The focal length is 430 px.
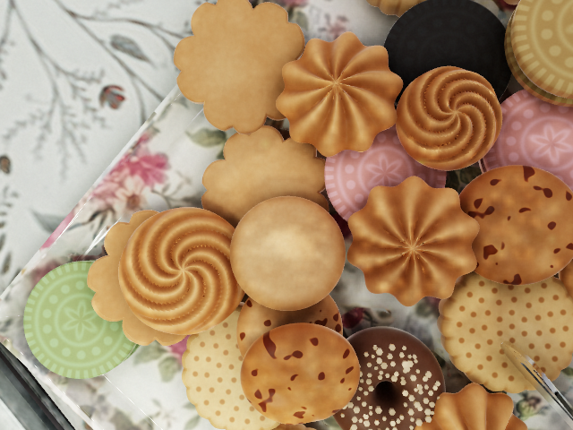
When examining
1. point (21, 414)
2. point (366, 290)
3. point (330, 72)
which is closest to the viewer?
point (330, 72)

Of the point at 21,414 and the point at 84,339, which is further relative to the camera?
the point at 21,414

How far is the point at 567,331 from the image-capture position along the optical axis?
0.155 m

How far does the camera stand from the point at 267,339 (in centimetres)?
14.5

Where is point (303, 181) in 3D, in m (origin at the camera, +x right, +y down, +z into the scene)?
(0.007, -0.013, 0.168)

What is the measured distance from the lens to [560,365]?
0.155 m

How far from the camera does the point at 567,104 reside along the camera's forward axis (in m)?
0.148

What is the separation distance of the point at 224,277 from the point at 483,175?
0.330 ft

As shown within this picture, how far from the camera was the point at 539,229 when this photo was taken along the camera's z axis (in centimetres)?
13.9

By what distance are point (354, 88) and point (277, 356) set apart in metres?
0.096

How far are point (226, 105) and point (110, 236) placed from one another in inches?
2.65

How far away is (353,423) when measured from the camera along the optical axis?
0.512ft

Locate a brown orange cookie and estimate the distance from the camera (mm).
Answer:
[295,362], 143 mm

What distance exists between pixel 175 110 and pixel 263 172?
45 mm

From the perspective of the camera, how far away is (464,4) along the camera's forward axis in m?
0.158

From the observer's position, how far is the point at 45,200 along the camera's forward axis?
19.2 cm

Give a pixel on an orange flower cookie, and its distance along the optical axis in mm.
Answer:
[364,93], 148 mm

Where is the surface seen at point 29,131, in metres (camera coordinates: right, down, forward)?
(-0.113, -0.037, 0.193)

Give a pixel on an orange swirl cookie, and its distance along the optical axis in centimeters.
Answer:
[427,111], 15.0 centimeters

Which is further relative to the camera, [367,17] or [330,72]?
[367,17]
